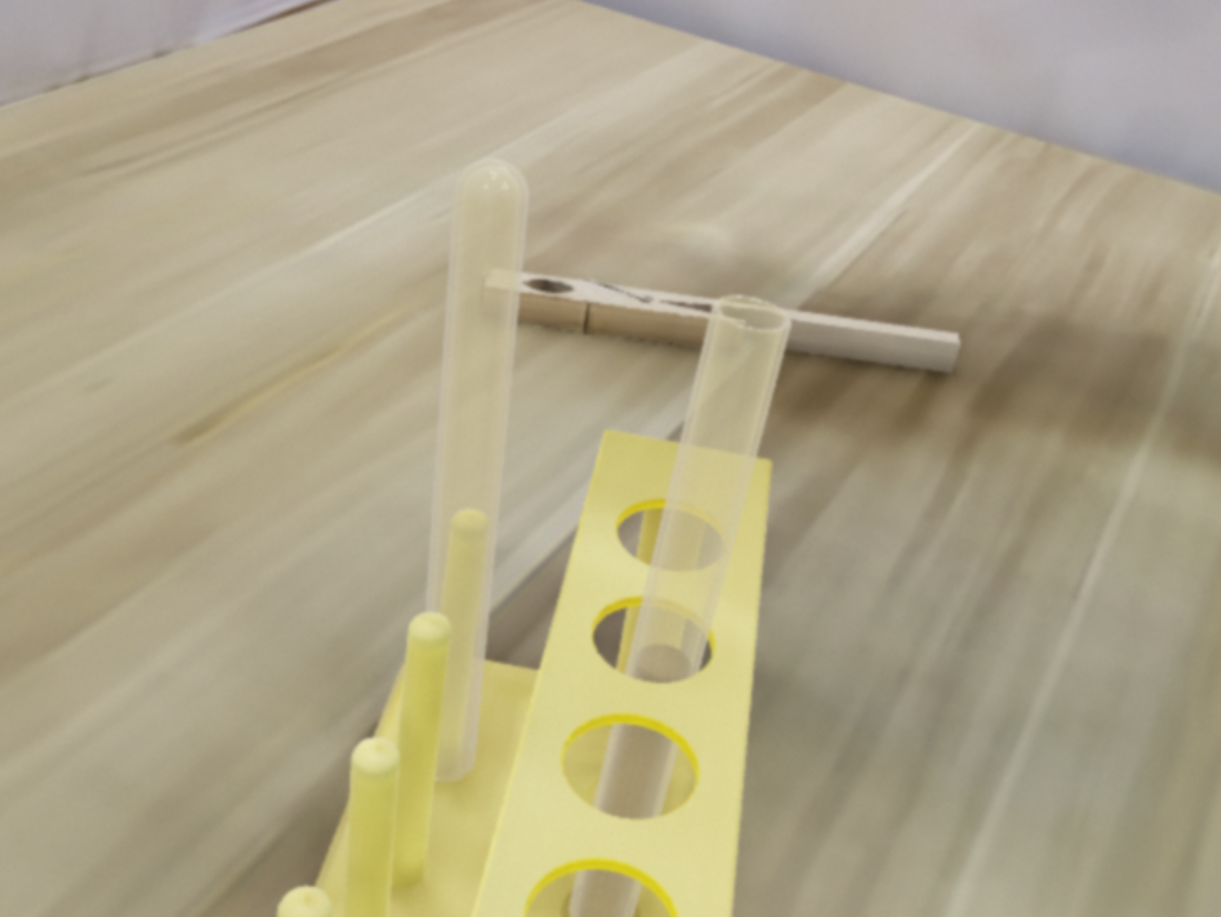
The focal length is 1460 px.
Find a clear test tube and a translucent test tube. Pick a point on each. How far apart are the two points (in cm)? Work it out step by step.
Clear test tube: pixel (700, 489), depth ≈ 25.3 cm
Translucent test tube: pixel (485, 311), depth ≈ 27.1 cm
Gap in the image plane ≈ 5.0 cm
Depth gap = 27.1 - 25.3 = 1.8 cm
Total distance = √(gap in the image plane² + depth gap²) = √(5.0² + 1.8²) = 5.3 cm
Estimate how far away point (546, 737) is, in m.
0.246
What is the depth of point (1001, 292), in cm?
62.2
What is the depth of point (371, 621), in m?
0.389
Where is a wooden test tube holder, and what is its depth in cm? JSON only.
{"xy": [672, 312], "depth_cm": 53.4}
